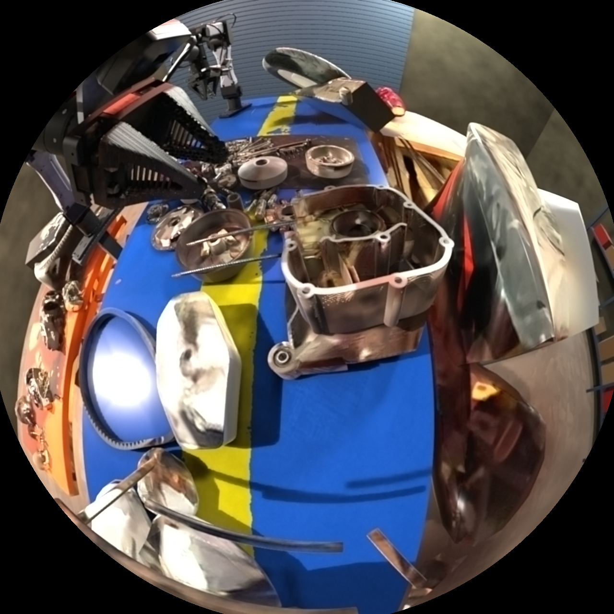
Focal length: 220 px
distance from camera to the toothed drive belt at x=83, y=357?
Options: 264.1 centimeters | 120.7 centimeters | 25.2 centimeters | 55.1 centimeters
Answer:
25.2 centimeters
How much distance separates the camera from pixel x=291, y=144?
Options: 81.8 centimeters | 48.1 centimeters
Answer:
48.1 centimeters
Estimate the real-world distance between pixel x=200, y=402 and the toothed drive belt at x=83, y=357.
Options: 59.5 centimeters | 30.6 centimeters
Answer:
30.6 centimeters
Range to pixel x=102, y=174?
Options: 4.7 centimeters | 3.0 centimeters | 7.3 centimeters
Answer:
7.3 centimeters
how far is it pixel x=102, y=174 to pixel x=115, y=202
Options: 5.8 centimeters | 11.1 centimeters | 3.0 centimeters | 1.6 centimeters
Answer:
3.0 centimeters
